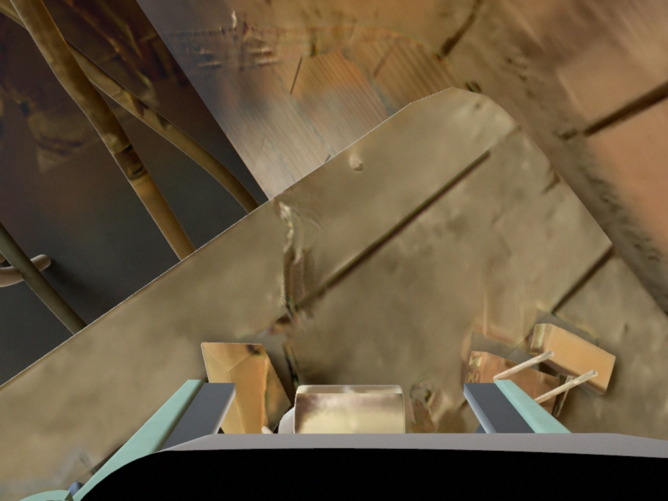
* **farther from camera (point x=142, y=387 vs point x=667, y=484):** point x=142, y=387
* **further back: point x=553, y=298 or point x=26, y=233:** point x=26, y=233
* **nearer item, point x=261, y=233 vs point x=181, y=209:** point x=261, y=233
* **camera-to-point x=89, y=12 distance (inches):** 45
